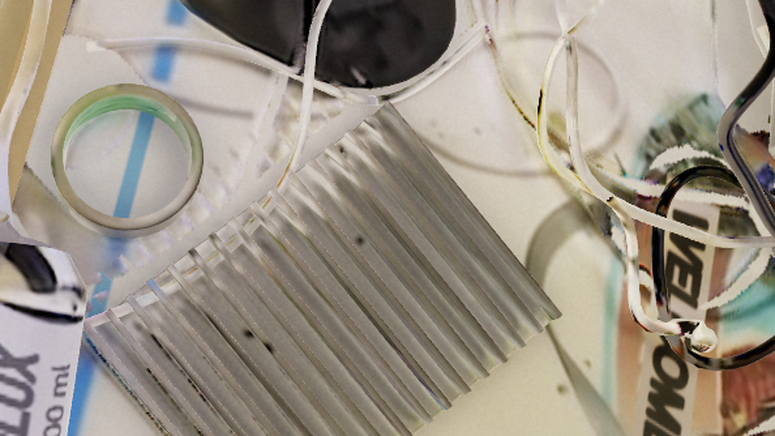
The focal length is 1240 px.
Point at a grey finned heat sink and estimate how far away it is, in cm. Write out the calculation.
Location: (376, 249)
Endpoints: (237, 216), (413, 434)
Size in pixels = √((413 - 237)² + (434 - 216)²) = 280 px
True size ≈ 9.2 cm
Depth = focal length · true size / size in pixels = 1240 · 9.2 / 280 = 40.7 cm
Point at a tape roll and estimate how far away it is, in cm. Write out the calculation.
Location: (121, 226)
Endpoints: (127, 83), (127, 238)
Size in pixels = 238 - 83 = 155 px
True size ≈ 4.9 cm
Depth = focal length · true size / size in pixels = 1240 · 4.9 / 155 = 39.2 cm
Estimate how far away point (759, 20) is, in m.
0.433
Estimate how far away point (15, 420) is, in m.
0.346
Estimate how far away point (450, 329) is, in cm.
40.7
